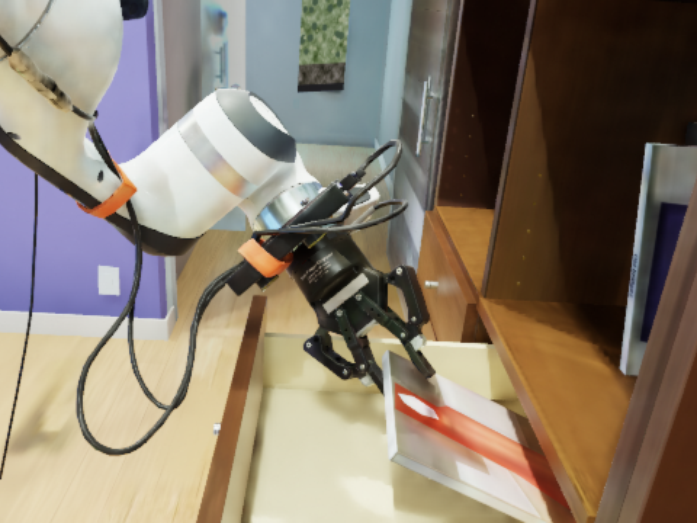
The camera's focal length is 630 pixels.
> Does the spot at (658, 106) or the spot at (93, 90) sit farther from the camera? Tell me briefly.
Probably the spot at (658, 106).
> Judging from the image, how far is the spot at (93, 90) from the spot at (217, 102)? Tell me briefly.
About 6.5 inches apart.
> What is the depth value of the spot at (548, 358)? Answer in a sentence.
The camera is 24.5 inches from the spot at (548, 358).
